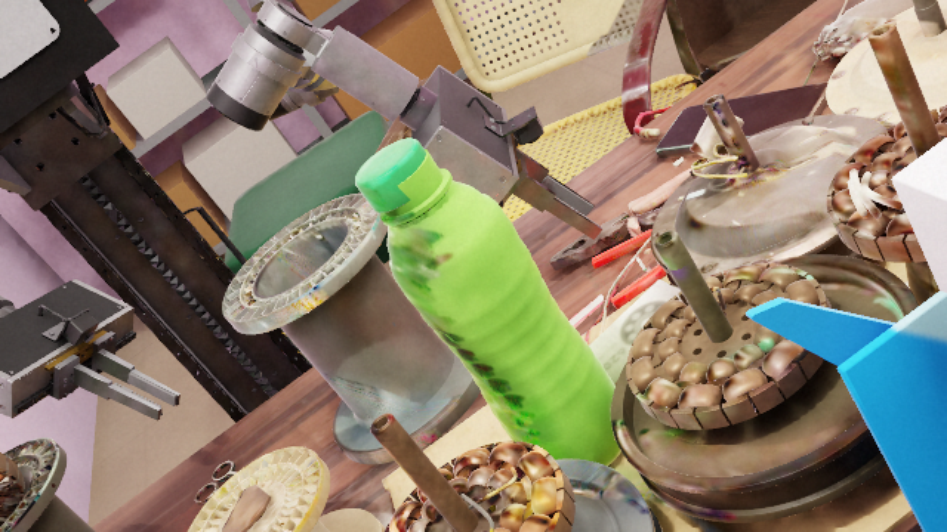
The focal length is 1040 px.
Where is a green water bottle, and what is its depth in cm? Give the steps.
Position in the image: (459, 247)
Edges: (453, 353), (547, 285)
Apparent span = √((547 − 453)² + (353 − 285)²) = 116 px
Actual span ≈ 7.5 cm
Depth = focal length × actual span / apparent span = 1040 × 7.5 / 116 = 67.2 cm
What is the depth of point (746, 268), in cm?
65.8
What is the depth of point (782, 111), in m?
0.947
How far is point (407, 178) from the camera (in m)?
0.613
